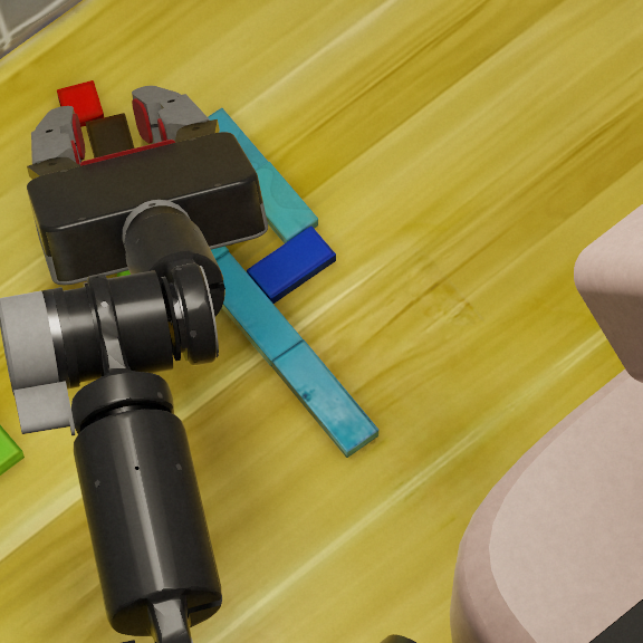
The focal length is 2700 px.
A ruler laid along the dark blue flat block @ x=303, y=261 would read about 0.06 metres.
In reality, the dark blue flat block @ x=303, y=261 is 0.03 metres wide.
The maximum extent of the long light blue block @ x=312, y=392 is roughly 0.09 metres.
To grasp the long light blue block @ x=312, y=392, the gripper must open about 0.03 metres.
